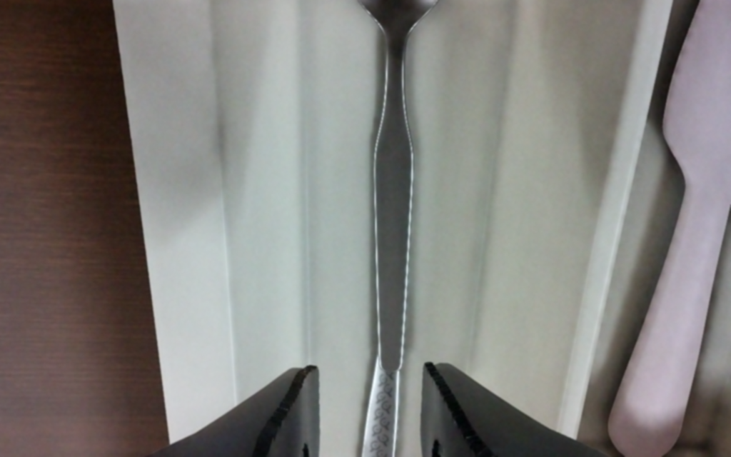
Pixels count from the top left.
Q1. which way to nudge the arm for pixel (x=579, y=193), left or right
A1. right

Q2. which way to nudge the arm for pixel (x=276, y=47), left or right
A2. left

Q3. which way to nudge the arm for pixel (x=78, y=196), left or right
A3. left

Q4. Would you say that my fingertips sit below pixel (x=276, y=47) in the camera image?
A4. yes

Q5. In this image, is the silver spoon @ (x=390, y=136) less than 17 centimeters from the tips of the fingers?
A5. yes

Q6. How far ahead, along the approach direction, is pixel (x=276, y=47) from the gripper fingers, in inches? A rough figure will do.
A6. 2 inches

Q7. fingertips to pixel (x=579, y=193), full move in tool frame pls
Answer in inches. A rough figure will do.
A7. right: 2 inches, up: 1 inch, forward: 1 inch

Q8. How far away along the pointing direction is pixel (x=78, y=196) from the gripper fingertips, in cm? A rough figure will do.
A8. 8 centimeters

